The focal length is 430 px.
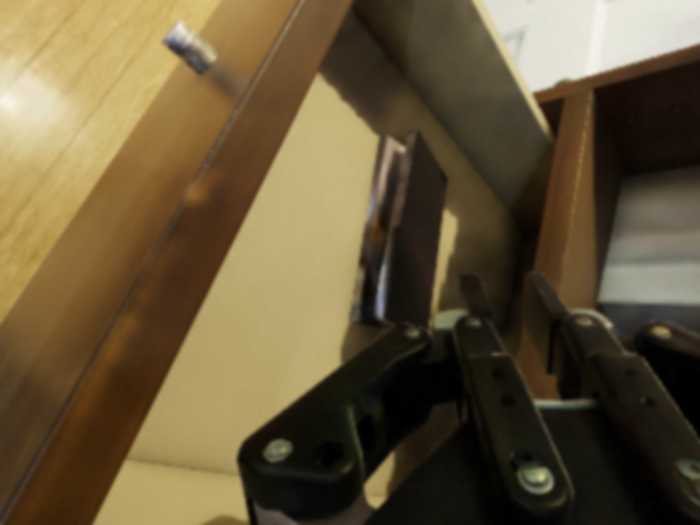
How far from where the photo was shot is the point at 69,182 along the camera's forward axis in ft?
3.512

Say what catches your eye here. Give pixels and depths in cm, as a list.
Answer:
- dark book (416, 193): 29.7 cm

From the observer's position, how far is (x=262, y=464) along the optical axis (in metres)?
0.080

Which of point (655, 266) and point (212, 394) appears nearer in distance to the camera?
point (212, 394)

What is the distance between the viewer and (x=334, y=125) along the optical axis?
0.282 m

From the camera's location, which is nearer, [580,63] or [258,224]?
[258,224]

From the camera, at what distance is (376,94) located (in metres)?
0.309

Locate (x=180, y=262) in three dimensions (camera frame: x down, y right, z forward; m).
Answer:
(0.000, -0.038, 0.109)

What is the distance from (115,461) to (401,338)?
68mm

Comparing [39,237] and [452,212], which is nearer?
[452,212]

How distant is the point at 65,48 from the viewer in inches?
42.20

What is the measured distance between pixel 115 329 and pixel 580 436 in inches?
3.89

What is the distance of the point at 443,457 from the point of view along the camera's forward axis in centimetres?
7.9

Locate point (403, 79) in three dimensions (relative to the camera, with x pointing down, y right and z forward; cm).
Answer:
(-14.4, 4.6, 32.9)

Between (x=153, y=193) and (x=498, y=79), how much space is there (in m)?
0.259

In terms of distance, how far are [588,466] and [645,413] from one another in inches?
0.60

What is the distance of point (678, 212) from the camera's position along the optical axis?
0.957 ft

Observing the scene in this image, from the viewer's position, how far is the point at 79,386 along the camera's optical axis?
0.096 meters
